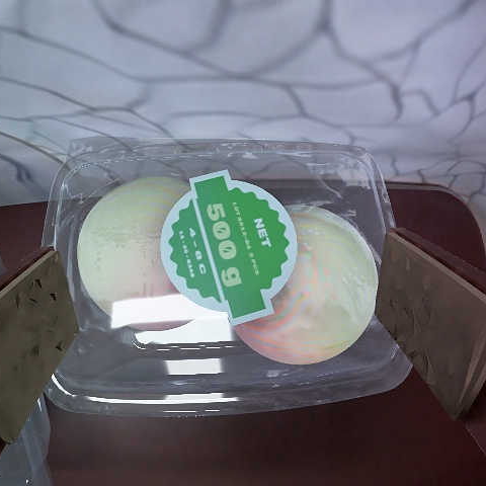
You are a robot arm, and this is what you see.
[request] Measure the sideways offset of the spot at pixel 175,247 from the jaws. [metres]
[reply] Left: 0.017 metres
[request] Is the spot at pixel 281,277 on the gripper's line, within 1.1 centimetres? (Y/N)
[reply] N
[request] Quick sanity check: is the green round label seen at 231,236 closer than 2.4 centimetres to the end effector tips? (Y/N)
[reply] N
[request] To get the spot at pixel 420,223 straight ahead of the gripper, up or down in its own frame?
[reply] Down
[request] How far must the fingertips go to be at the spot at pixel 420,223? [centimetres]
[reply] ~20.4 centimetres
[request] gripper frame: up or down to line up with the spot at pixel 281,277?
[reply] Down
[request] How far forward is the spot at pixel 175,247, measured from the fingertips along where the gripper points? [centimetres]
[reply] ~4.5 centimetres
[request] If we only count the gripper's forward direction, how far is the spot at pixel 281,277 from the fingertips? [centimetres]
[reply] ~3.9 centimetres
